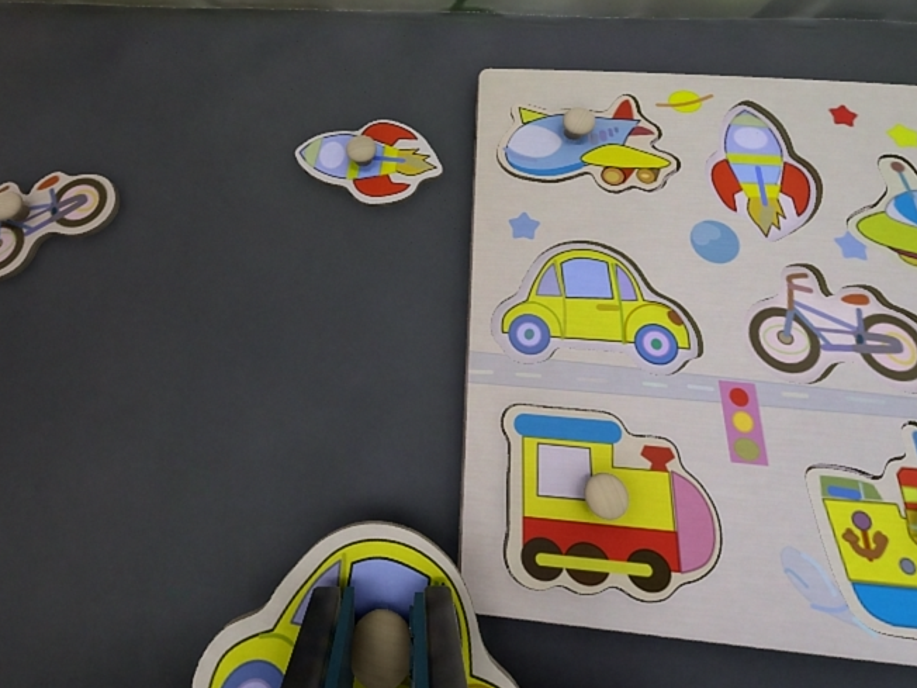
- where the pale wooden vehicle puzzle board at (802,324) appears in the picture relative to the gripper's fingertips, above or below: Above.
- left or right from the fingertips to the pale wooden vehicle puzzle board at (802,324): Right.
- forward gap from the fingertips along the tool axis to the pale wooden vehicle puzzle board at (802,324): 67mm.
